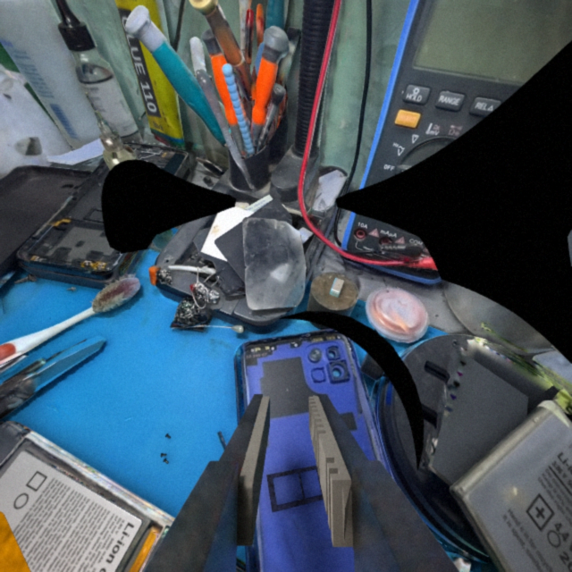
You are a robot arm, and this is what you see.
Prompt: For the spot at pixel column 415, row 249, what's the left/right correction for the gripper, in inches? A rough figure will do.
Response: I'd say 4 inches right.

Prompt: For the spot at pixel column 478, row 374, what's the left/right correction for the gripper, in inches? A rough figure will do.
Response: I'd say 4 inches right.

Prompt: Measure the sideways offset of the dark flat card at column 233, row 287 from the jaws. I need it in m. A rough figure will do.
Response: 0.04 meters left, more or less.

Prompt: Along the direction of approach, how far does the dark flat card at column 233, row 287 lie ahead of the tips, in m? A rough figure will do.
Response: Estimated 0.07 meters.

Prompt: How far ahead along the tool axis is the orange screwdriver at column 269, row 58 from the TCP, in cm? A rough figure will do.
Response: 4 centimeters or so.

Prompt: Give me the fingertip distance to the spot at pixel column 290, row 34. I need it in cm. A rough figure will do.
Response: Something like 25 centimeters.

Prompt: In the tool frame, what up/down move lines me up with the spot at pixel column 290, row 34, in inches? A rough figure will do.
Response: It's 9 inches up in the gripper's frame.

